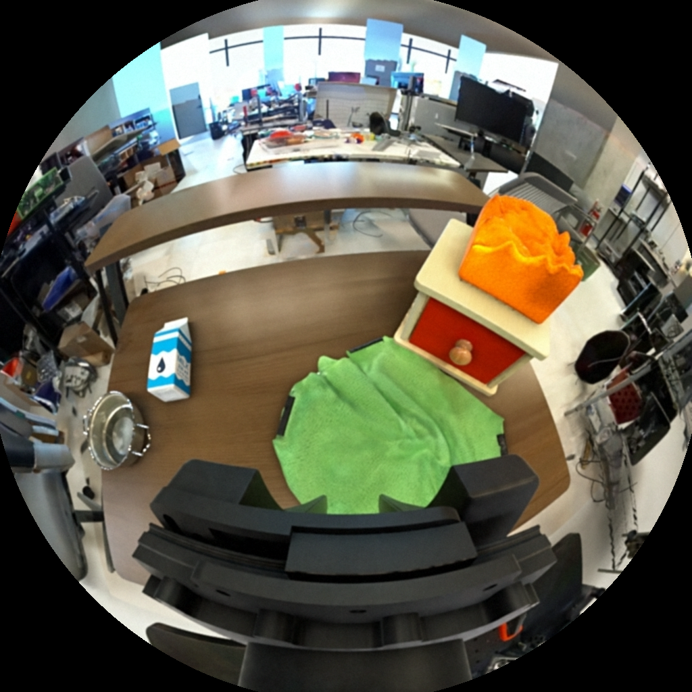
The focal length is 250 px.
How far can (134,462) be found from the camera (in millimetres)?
197

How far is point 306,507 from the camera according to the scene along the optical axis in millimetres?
93

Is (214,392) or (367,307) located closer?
(214,392)

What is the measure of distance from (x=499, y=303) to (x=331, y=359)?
0.617 feet

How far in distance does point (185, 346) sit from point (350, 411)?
0.215 metres

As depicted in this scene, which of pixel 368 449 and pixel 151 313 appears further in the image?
pixel 151 313

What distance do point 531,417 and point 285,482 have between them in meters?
0.313

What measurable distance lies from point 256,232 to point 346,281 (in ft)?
4.883

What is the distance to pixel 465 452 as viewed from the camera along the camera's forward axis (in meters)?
0.229

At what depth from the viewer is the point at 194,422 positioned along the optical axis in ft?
0.765

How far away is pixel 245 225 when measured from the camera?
5.086 ft

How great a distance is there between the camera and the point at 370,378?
0.270 m

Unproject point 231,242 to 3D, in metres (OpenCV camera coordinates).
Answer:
(-0.780, -0.707, 1.449)

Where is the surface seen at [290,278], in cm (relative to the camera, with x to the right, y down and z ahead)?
(-8.1, -10.0, 34.7)

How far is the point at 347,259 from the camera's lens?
37.3 centimetres

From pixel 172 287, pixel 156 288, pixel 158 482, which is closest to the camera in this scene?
pixel 158 482

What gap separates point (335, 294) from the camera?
1.096 ft
